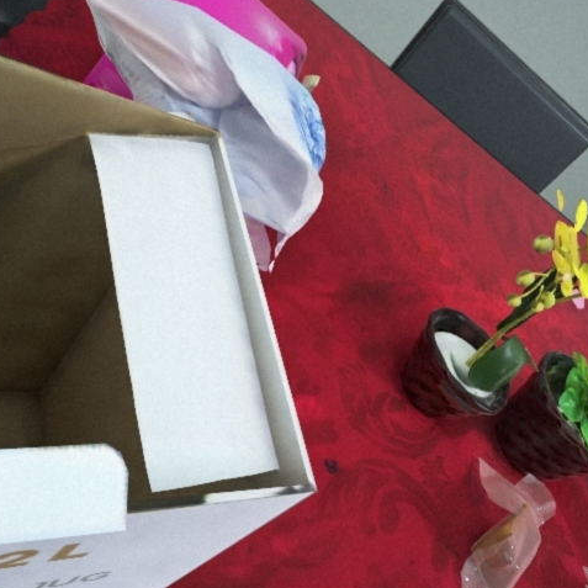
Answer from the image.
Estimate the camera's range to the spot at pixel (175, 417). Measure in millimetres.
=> approximately 205 millimetres
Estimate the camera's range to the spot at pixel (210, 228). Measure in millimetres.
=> approximately 260 millimetres
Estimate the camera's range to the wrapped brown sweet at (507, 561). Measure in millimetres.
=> approximately 531 millimetres
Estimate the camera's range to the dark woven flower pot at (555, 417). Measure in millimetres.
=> approximately 628 millimetres
